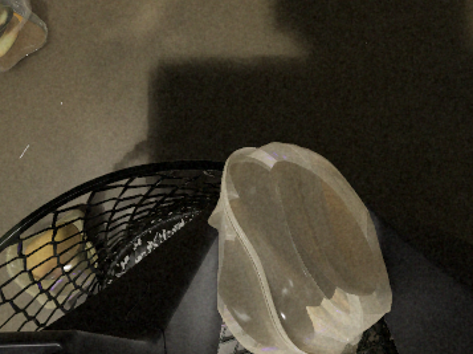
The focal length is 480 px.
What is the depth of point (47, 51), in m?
0.258
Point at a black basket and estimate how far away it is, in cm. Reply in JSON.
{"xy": [21, 228], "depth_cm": 14.4}
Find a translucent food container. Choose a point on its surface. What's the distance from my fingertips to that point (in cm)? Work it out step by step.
Where the fingertips would meet: at (292, 226), depth ≈ 10.9 cm
Translucent food container: at (288, 214), depth ≈ 8.2 cm
Forward = object depth - fingertip depth = 8.2 - 10.9 = -2.7 cm
Right of the fingertips ≈ -0.3 cm
Down from the fingertips ≈ -0.8 cm
Total distance = √(forward² + right² + down²) = √((-2.7)² + (-0.3)² + (-0.8)²) = 2.8 cm
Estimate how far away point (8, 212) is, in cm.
25.2
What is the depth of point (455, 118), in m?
0.255
